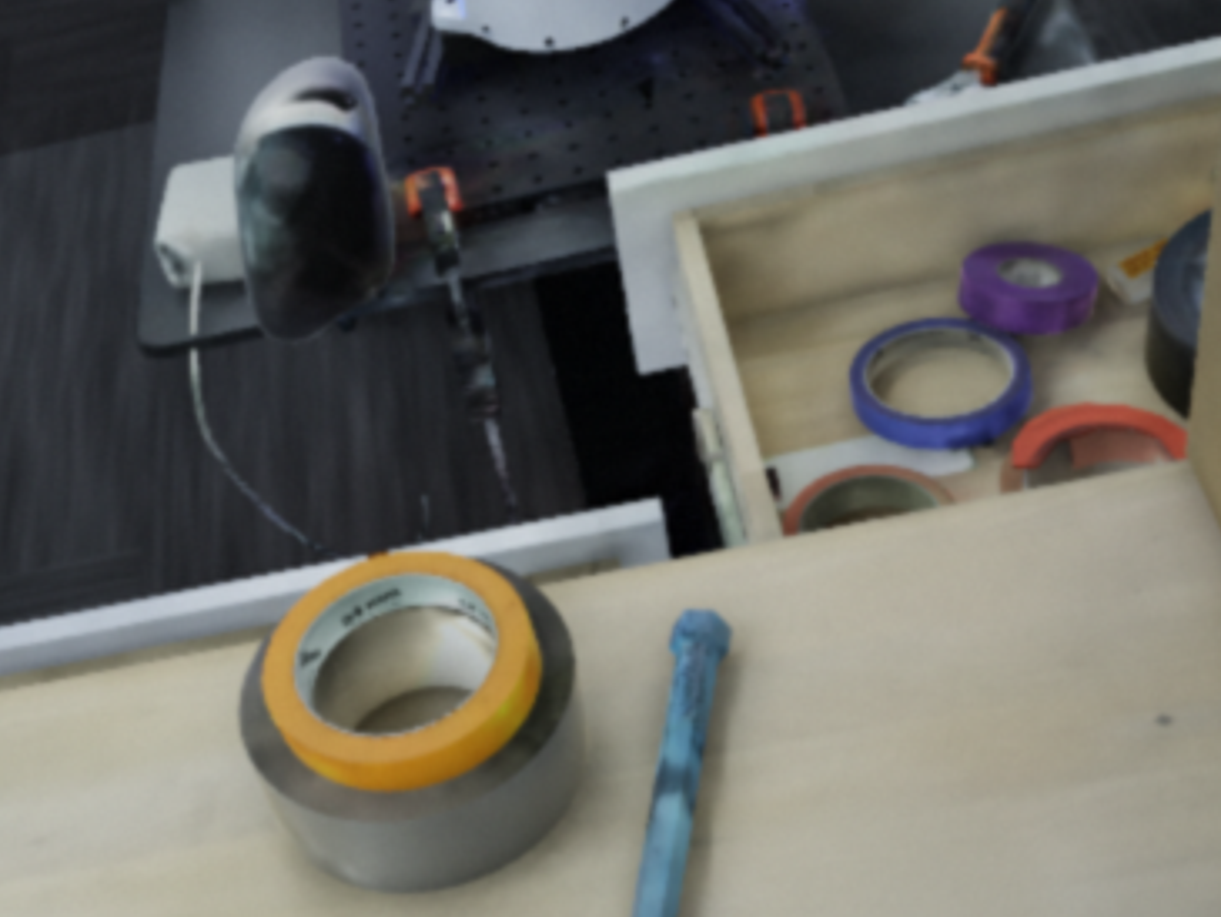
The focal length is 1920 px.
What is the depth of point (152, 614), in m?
1.14
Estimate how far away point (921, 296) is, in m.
1.11
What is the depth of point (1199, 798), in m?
0.68
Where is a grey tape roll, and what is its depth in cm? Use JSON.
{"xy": [526, 801], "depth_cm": 71.1}
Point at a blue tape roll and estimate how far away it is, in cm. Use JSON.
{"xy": [928, 436], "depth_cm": 101.5}
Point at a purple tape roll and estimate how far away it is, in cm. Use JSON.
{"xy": [1005, 279], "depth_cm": 105.5}
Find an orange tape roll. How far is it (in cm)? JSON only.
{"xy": [399, 761], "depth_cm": 68.6}
